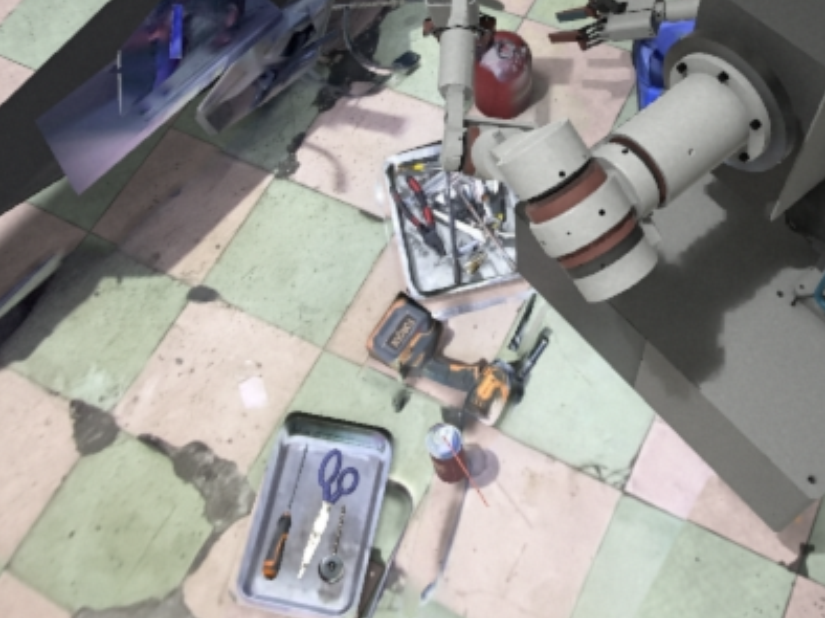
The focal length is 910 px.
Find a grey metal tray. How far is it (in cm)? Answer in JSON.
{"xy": [354, 436], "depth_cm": 160.4}
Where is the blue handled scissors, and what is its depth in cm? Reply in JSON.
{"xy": [323, 516], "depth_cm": 153.4}
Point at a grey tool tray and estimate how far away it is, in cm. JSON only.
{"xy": [415, 269], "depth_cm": 175.8}
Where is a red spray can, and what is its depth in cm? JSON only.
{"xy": [442, 440], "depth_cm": 140.3}
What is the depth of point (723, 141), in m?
0.91
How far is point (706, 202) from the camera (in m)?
1.32
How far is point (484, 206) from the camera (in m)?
1.78
